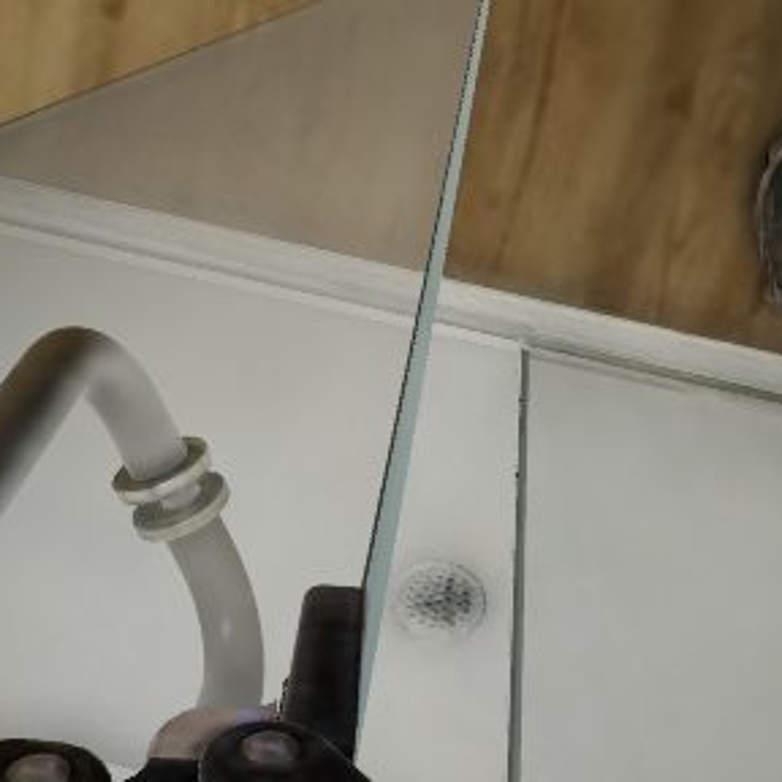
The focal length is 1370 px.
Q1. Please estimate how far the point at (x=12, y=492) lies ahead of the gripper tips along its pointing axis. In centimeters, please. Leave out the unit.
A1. 13.9

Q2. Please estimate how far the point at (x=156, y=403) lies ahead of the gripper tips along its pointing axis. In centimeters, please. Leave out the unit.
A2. 23.2

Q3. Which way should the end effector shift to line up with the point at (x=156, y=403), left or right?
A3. left

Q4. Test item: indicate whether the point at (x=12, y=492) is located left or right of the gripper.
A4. left

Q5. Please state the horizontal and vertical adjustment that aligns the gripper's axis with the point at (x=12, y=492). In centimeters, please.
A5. 12.3 to the left, then 2.6 down

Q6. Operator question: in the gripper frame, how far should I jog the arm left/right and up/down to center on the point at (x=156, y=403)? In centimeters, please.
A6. 10.7 to the left, then 2.9 down

